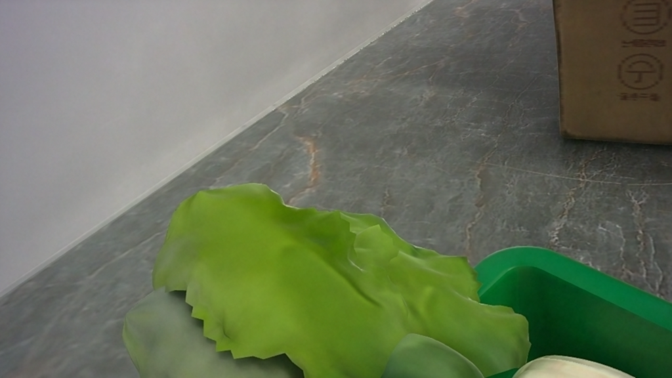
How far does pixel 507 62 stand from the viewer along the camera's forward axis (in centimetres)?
50.5

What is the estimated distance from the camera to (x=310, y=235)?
0.16 m

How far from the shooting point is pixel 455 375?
0.13m

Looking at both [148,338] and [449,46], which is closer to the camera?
[148,338]

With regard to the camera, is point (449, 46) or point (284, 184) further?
point (449, 46)

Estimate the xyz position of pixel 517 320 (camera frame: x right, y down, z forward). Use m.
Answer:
(0.050, 0.036, 0.162)

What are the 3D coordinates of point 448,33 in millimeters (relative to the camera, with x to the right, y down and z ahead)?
(111, -154, 585)

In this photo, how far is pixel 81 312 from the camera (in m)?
0.35

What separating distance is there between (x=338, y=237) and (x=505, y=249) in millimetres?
94

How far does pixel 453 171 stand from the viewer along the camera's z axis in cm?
38.9

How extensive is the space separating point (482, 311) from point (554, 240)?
17.3cm

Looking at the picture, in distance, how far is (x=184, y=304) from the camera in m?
0.14

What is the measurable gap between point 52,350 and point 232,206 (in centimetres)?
23.5

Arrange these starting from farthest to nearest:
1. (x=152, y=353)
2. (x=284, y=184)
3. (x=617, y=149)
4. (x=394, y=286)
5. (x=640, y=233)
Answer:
(x=284, y=184) → (x=617, y=149) → (x=640, y=233) → (x=394, y=286) → (x=152, y=353)

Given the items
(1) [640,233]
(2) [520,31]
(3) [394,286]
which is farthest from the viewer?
(2) [520,31]

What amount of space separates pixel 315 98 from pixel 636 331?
37.3 cm

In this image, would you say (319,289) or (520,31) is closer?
(319,289)

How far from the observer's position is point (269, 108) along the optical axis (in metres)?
0.56

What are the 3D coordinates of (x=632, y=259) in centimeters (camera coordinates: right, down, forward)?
(14.7, 3.5, 29.5)

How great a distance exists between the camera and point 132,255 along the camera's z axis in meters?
0.39

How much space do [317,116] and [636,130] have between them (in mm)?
242

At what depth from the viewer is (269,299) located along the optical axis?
13.4 cm
